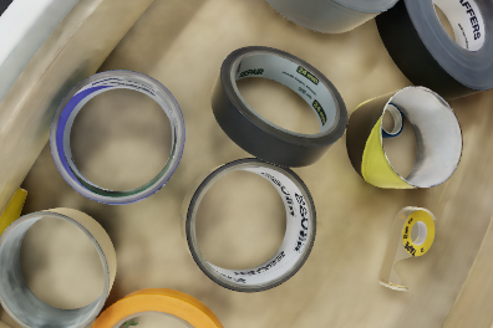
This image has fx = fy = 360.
The black tape roll at (301,241) has a width of 9 centimetres.
Between the tape roll at (62,112) and the black tape roll at (301,241), the one lying at greater depth is the black tape roll.
The distance separating the black tape roll at (301,241) and the tape roll at (62,112) is roughly 18 centimetres.
The dark tape roll at (447,59) sits 26 centimetres from the camera.
